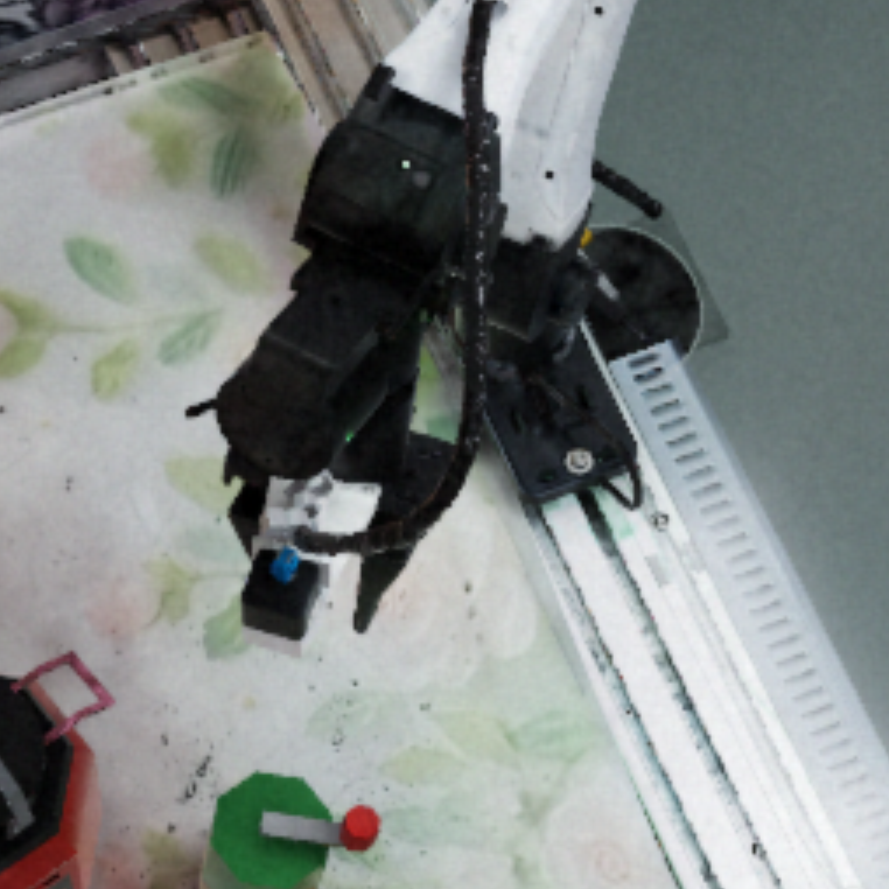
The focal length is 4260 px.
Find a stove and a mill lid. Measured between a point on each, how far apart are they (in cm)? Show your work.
Stove: pixel (57, 852), depth ~ 213.0 cm
Mill lid: pixel (281, 848), depth ~ 213.9 cm
Offset in the image plane ~ 11.1 cm
Depth offset = 213.9 - 213.0 = 0.9 cm
Distance = sqrt(offset in the image plane**2 + depth offset**2) = sqrt(11.1**2 + 0.9**2) = 11.1 cm
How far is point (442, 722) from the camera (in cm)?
226.9
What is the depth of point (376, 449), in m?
2.010
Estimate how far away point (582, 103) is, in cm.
214.9
